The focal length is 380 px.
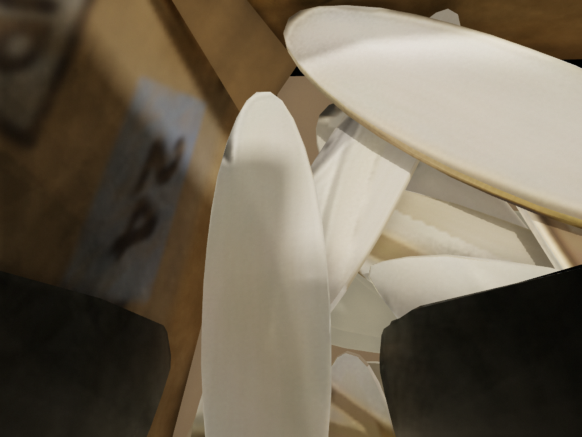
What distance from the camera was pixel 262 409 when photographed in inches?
3.08

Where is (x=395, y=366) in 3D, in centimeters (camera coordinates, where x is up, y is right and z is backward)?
(-2.7, 1.9, -6.8)

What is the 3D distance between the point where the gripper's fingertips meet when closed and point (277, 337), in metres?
0.008

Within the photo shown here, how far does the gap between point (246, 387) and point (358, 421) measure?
1.06 inches

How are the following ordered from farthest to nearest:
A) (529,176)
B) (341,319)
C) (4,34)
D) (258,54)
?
(258,54)
(341,319)
(529,176)
(4,34)

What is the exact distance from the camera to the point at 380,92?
8.7 cm

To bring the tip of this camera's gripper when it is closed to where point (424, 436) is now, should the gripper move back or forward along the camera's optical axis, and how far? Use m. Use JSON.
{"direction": "back", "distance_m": 0.023}

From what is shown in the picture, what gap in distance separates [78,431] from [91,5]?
6.6 cm

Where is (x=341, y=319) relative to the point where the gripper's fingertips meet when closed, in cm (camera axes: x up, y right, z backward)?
(-0.6, 1.7, -1.9)

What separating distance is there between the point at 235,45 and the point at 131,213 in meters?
0.06

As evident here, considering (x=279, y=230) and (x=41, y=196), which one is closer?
(x=41, y=196)

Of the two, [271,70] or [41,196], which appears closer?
[41,196]

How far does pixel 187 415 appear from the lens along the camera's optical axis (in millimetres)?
118

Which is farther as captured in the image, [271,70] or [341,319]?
[271,70]

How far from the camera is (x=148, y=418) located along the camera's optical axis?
68 mm

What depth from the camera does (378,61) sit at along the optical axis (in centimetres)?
8.9

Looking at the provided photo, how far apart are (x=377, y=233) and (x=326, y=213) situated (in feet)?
0.04

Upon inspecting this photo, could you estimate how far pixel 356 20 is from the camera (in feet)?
0.31

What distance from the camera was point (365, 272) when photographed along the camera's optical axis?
8.7 cm

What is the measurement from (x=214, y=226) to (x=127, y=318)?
0.120 feet

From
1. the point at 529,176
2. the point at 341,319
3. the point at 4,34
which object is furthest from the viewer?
the point at 341,319

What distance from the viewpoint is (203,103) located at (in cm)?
10.5

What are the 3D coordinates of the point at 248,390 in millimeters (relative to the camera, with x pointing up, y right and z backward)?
(-36, -9, -80)

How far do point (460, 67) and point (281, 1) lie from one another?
49mm

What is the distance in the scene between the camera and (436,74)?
85 millimetres

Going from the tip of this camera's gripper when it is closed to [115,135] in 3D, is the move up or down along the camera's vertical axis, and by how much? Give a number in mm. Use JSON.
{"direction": "up", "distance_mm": 37}

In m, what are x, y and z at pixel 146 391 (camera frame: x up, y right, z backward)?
(-0.031, -0.026, -0.069)
